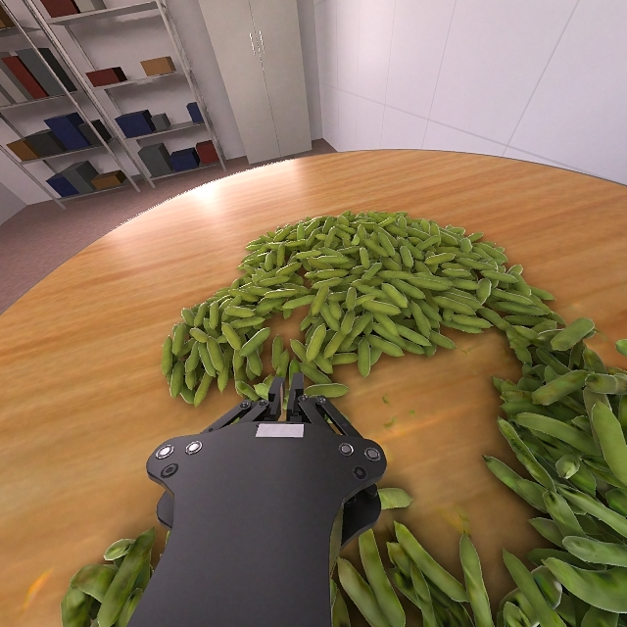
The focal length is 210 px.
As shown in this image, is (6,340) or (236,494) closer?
(236,494)

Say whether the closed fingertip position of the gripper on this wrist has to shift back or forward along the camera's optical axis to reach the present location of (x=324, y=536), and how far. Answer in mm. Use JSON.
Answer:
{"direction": "back", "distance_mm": 95}

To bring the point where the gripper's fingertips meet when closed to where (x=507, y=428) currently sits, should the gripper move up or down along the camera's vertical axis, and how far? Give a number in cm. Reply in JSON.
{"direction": "down", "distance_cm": 4.2}

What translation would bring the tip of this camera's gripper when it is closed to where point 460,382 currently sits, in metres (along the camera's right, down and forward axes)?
(0.169, 0.022, 0.064)

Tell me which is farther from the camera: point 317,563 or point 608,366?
point 608,366

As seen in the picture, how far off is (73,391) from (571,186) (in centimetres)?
87.6

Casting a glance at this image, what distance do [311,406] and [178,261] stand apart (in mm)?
427

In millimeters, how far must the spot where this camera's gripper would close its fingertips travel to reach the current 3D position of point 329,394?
78

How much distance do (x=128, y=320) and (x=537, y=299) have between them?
0.566 meters

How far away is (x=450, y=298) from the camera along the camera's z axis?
0.251m

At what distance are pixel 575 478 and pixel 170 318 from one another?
1.467ft

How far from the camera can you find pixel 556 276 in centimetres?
28.1

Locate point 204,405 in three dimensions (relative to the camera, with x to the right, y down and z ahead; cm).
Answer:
(-12.2, 10.2, 23.4)

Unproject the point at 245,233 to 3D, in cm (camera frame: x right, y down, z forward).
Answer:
(-14.4, -16.9, 44.5)

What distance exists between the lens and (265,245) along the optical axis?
0.366 meters

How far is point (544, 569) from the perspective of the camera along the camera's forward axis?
12.9 cm

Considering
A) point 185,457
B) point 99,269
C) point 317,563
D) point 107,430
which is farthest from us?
point 99,269

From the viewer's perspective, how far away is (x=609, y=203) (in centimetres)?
35.9

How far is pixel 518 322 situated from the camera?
0.788 ft

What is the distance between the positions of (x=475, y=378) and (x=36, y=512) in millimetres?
437

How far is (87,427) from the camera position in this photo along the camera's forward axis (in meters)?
0.235

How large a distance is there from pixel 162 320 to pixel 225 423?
288 mm

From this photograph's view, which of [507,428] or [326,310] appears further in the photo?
[326,310]

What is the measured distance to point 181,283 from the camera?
369 mm

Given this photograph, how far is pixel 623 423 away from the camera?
139 mm

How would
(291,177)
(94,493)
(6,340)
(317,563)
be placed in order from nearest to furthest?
(317,563), (94,493), (6,340), (291,177)

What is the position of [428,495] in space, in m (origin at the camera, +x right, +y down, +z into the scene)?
(0.092, 0.145, 0.168)
